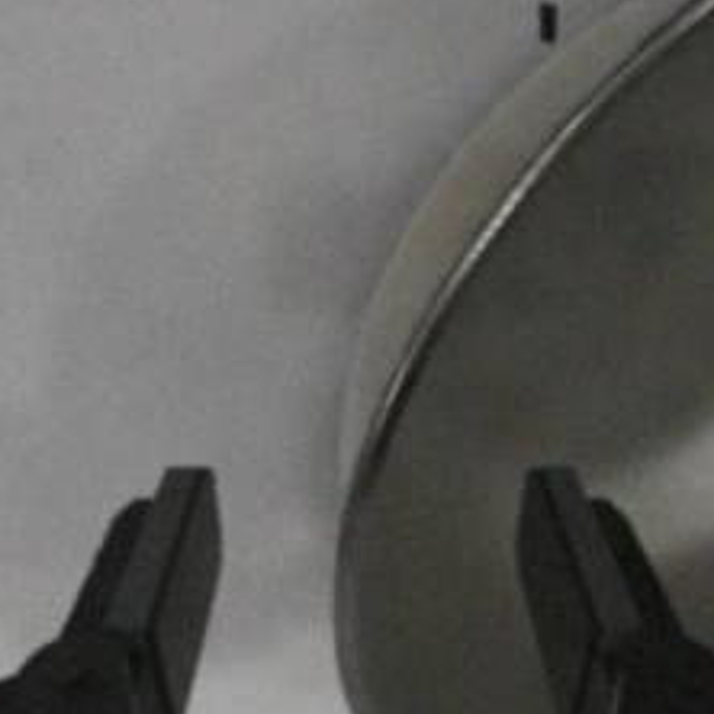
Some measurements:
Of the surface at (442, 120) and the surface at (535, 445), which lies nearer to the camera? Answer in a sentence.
Pretty sure it's the surface at (442, 120).
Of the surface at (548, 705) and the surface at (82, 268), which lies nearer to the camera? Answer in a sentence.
Pretty sure it's the surface at (82, 268).
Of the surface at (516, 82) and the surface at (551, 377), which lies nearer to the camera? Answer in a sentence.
Pretty sure it's the surface at (516, 82).
